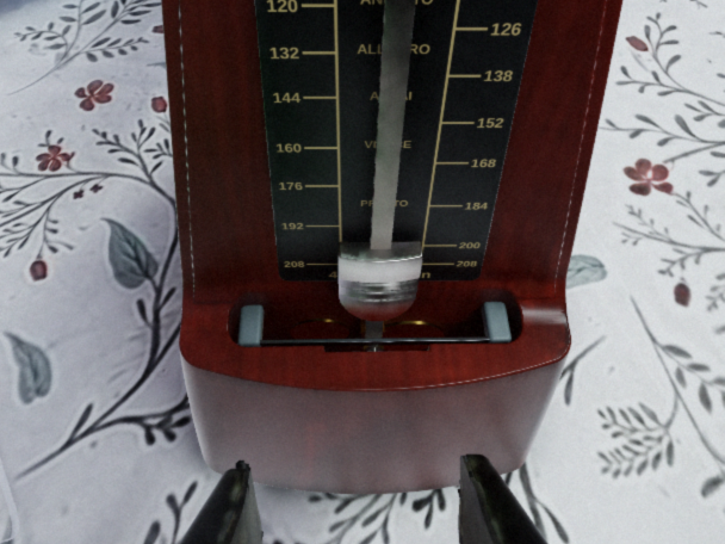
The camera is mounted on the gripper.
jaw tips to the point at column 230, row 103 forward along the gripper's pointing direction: 2.1 centimeters.
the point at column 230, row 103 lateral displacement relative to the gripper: 2.0 centimeters left.
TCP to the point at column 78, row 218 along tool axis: 12.2 centimeters.
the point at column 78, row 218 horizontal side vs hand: Left.
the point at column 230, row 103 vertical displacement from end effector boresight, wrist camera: 5.8 centimeters up.
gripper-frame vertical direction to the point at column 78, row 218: Down.
